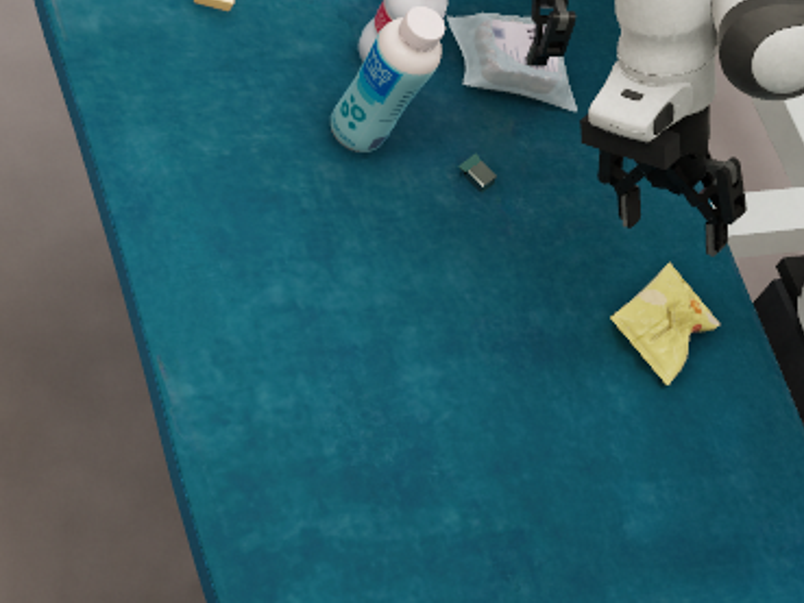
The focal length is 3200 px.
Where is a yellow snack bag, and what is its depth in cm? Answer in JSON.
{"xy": [663, 310], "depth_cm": 320.9}
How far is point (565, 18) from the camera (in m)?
3.197
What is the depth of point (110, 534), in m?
3.726
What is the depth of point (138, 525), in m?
3.746
